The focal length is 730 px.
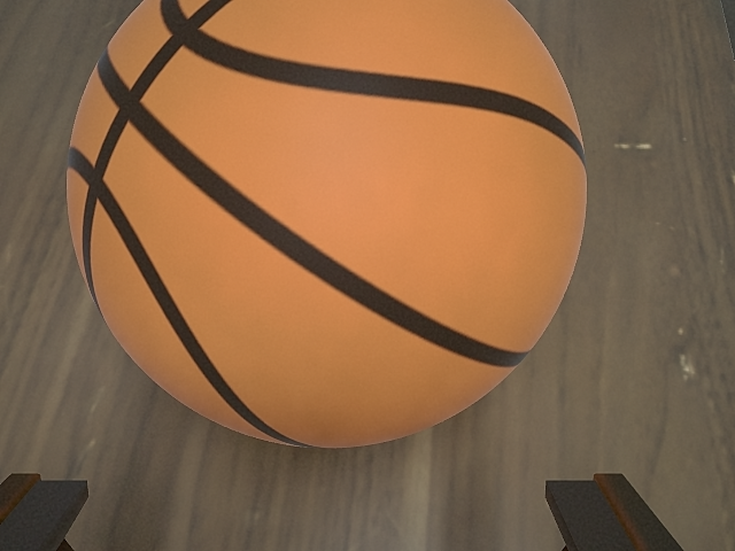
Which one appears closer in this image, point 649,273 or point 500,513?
point 500,513

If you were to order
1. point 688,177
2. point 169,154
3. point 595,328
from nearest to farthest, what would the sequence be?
point 169,154, point 595,328, point 688,177

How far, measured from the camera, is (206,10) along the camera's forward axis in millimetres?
127

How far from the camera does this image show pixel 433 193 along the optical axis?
0.120 metres

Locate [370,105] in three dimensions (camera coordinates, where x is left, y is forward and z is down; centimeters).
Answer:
(0.0, 11.8, -2.7)

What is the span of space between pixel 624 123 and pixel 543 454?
130 mm

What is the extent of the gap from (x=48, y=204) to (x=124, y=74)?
0.132m

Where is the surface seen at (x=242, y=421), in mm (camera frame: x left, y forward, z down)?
(25, 146, 29)

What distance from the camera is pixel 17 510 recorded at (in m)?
0.104

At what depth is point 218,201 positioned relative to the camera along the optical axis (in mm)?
119

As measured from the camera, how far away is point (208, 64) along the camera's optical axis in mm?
122

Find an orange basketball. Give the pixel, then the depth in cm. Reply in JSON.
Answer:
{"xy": [284, 263], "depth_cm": 11.9}

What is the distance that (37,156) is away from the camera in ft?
0.845

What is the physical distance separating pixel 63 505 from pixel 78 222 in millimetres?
58

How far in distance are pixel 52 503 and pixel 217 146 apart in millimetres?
59

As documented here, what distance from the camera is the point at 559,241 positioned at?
141 mm

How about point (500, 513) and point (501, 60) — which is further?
point (500, 513)

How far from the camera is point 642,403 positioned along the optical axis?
0.691ft
